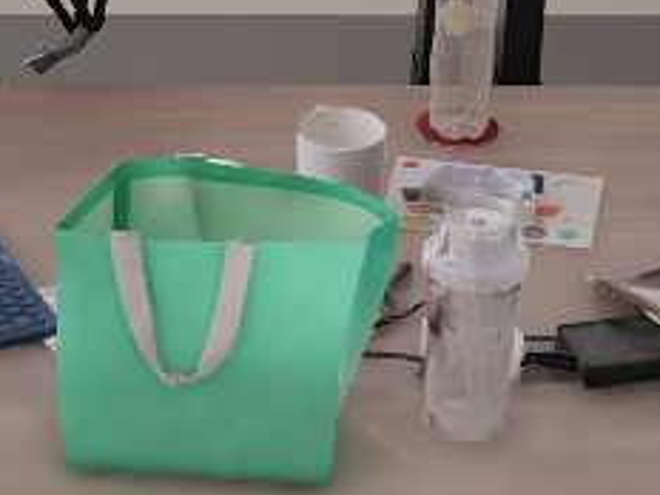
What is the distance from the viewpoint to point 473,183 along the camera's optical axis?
3566 millimetres

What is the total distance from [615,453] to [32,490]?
52.5 centimetres

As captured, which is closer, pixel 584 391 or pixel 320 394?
pixel 320 394

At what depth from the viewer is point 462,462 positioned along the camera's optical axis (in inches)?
124.16

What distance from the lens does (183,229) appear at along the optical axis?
3.108 meters

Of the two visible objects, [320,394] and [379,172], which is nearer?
[320,394]

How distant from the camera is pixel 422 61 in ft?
13.567

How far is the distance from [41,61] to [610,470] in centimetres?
77.1

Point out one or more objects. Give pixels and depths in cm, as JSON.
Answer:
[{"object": "translucent bottle", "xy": [485, 285], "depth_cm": 308.6}, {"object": "white sticker sheet", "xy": [576, 200], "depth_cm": 358.2}, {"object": "green tote bag", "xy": [177, 311], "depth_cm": 300.2}]

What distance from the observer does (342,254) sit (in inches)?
117.91

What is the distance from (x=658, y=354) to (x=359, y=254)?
0.409 metres

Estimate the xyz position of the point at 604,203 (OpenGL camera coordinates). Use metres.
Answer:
(0.277, 0.045, -3.584)

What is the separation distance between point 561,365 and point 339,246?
1.202 feet

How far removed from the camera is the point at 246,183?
3.099 meters

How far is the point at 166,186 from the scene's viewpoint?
3.083m

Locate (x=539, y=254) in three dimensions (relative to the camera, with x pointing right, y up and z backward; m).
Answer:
(0.205, -0.007, -3.487)

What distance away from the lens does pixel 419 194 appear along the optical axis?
357.8cm

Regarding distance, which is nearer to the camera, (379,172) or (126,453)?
(126,453)
